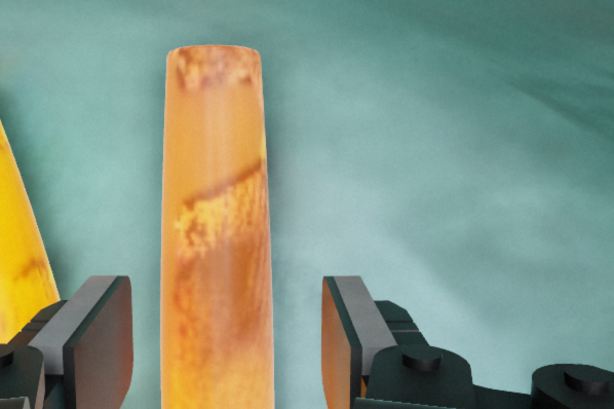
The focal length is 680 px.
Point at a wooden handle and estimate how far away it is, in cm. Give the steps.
Position in the image: (221, 396)
Edges: (161, 254), (270, 254)
Span in pixels = 270 - 161 = 109 px
Physical span ≈ 2.6 cm
Depth = focal length × physical span / span in pixels = 680 × 2.6 / 109 = 16.2 cm
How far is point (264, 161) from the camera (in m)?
0.162
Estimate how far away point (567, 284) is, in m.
0.184
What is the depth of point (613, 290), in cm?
18.4
